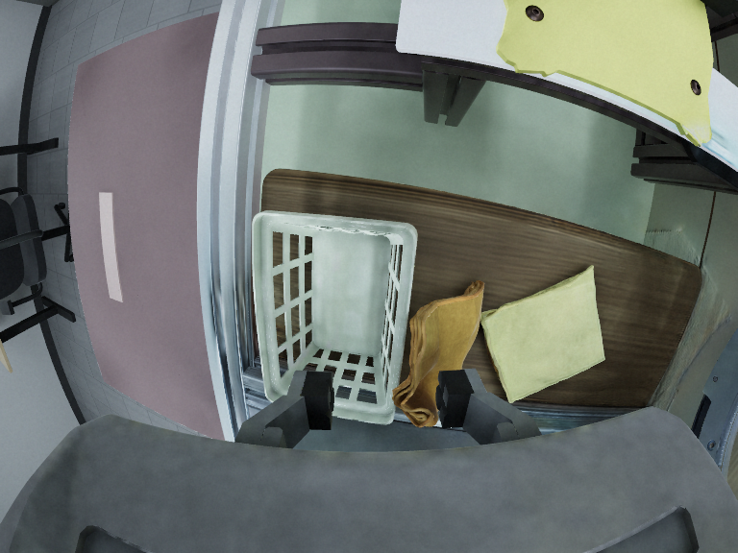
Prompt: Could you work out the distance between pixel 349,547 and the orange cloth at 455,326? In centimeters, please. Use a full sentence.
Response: As the crow flies, pixel 349,547 to the orange cloth at 455,326 is 16.8 centimeters.

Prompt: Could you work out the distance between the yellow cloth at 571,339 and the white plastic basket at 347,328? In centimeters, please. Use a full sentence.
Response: As the crow flies, the yellow cloth at 571,339 to the white plastic basket at 347,328 is 19.7 centimeters.

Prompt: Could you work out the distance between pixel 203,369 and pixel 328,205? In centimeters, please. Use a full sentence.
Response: As the crow flies, pixel 203,369 to pixel 328,205 is 43.2 centimeters.

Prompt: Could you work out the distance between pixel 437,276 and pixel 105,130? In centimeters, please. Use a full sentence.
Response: As the crow flies, pixel 437,276 to pixel 105,130 is 61.7 centimeters.

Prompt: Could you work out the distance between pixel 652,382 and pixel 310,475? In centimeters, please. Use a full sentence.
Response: As the crow flies, pixel 652,382 to pixel 310,475 is 37.3 centimeters.

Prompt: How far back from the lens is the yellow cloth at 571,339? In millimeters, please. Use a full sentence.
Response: The yellow cloth at 571,339 lies at roughly 233 millimeters from the camera.

